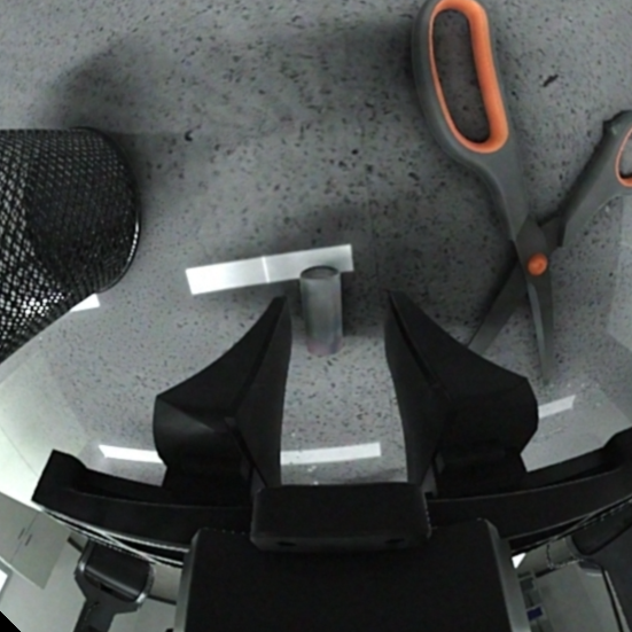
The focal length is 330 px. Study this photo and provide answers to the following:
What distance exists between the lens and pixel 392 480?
0.622ft

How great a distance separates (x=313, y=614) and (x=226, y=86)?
147 millimetres

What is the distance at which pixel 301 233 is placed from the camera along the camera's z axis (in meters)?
0.126

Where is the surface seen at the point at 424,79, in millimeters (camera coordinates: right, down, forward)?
(36, -81, 87)

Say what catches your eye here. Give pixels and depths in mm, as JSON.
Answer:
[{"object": "black mesh bin", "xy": [73, 236], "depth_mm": 85}]

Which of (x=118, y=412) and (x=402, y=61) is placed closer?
(x=402, y=61)

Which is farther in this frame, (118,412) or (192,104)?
(118,412)

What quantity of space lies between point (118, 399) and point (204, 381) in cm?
14.4

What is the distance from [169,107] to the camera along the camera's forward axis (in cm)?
10.5

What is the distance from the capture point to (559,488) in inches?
1.69

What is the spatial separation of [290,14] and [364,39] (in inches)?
1.22

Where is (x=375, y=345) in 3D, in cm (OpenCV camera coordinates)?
(2.7, 1.4, 14.6)

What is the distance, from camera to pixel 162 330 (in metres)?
0.149

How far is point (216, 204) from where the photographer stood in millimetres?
122

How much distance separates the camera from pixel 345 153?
0.111 metres

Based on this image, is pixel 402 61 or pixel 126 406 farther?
pixel 126 406

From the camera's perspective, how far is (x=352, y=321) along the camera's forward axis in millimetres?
141

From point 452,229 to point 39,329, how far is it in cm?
16.1
